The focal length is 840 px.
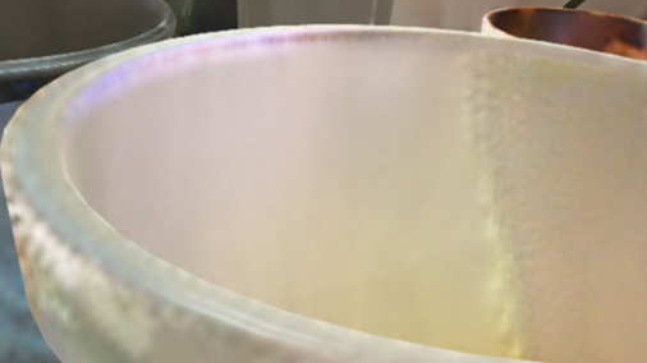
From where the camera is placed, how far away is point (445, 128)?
30.6 cm

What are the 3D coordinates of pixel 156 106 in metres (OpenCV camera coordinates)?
(-0.047, -0.021, 0.247)

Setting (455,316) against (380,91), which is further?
(455,316)

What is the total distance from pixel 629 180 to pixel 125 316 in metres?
0.208

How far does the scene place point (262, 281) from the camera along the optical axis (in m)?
0.304

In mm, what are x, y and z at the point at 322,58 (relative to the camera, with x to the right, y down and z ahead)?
(0, -41, 289)

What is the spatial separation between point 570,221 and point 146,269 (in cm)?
20.7

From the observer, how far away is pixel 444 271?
0.324m

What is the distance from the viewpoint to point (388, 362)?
4.37 inches

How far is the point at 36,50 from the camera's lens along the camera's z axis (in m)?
1.180

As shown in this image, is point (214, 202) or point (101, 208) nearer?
point (101, 208)

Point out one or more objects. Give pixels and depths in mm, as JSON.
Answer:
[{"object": "white bucket", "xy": [233, 251], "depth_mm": 291}]

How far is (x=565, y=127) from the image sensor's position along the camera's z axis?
0.963ft

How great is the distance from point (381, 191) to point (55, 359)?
204 millimetres

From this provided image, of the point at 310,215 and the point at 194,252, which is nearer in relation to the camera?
the point at 194,252

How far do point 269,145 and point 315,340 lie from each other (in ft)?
0.582

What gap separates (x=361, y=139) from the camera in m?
0.304

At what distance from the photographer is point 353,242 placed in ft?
1.040
